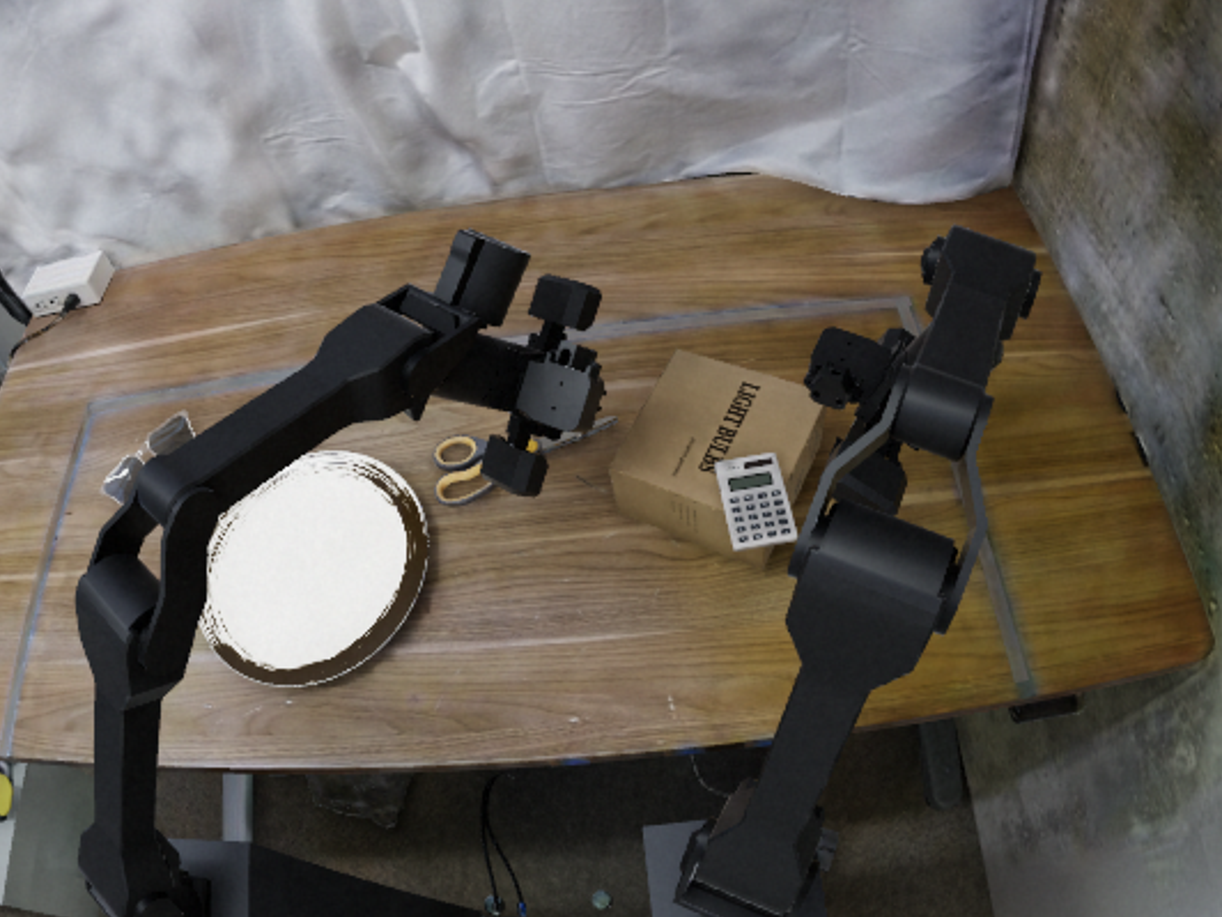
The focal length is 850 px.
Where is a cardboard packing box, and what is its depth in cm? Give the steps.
Pixel: (729, 403)
Edges: (682, 537), (749, 370)
Apparent size = √((749 − 682)² + (537 − 370)²) = 180 px
Real size ≈ 16.9 cm
Distance = focal length × real size ÷ apparent size = 850 × 16.9 ÷ 180 = 79.8 cm
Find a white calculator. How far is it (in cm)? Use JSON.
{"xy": [754, 490], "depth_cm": 72.7}
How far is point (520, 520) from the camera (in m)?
0.82
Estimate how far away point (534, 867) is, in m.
1.42
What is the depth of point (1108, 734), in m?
0.96
